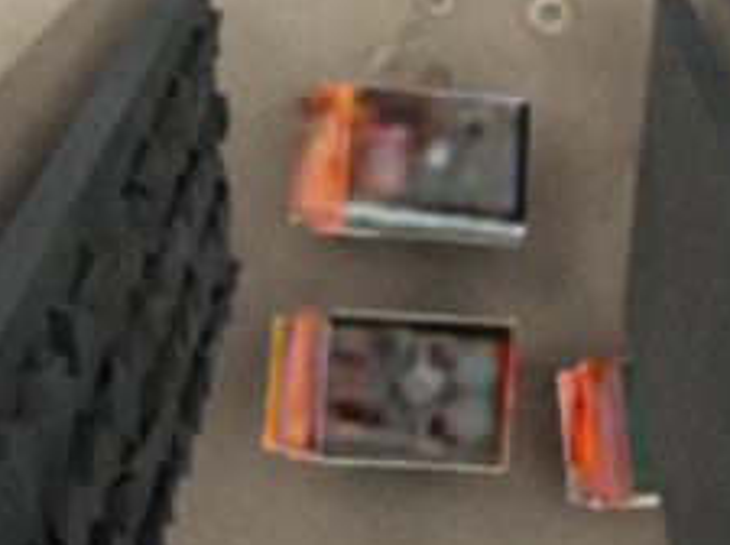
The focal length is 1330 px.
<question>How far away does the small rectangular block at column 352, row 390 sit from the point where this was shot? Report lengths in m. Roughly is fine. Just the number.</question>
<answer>0.11</answer>
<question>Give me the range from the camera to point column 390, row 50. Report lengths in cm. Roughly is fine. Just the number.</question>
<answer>12</answer>
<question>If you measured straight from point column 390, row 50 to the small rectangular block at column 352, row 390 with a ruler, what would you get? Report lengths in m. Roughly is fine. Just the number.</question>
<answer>0.03</answer>
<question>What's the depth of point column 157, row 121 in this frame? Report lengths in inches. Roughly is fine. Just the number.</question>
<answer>3</answer>
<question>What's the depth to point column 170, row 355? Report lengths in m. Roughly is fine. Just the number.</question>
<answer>0.07</answer>
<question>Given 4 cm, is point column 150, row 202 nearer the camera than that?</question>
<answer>nope</answer>
